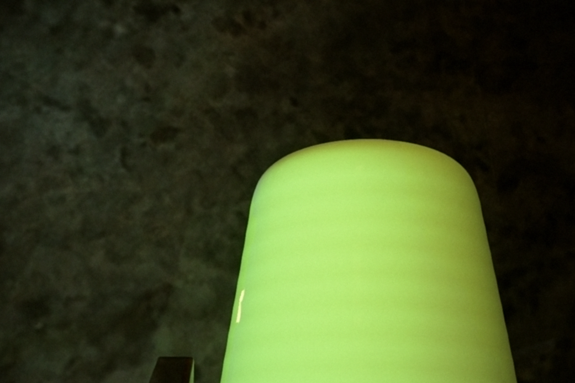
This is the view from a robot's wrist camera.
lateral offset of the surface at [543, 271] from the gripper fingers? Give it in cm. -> 6.7 right
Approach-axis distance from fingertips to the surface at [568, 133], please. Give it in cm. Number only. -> 11.8
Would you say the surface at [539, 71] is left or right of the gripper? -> right
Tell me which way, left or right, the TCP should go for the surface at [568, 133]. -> right
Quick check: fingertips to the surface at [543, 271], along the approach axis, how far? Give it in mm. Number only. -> 91
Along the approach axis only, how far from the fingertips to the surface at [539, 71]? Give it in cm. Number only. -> 12.4
